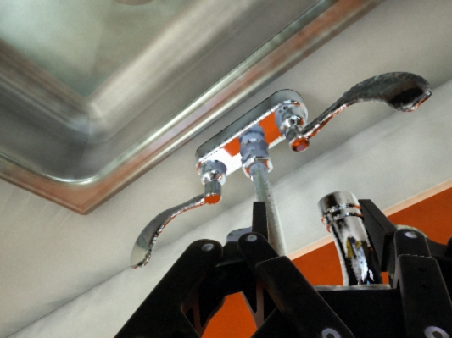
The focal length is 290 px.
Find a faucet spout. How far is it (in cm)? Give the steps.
Location: (348, 222)
Endpoints: (335, 245), (368, 234)
Size in pixels = √((368 - 335)² + (245 - 234)²) = 35 px
True size ≈ 1.5 cm
Distance from the camera = focal length · true size / size in pixels = 290 · 1.5 / 35 = 12.4 cm
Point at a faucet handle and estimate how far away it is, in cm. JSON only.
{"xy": [150, 231], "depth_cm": 30.5}
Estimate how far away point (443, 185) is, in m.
0.27
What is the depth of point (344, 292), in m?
0.09
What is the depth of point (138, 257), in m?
0.29
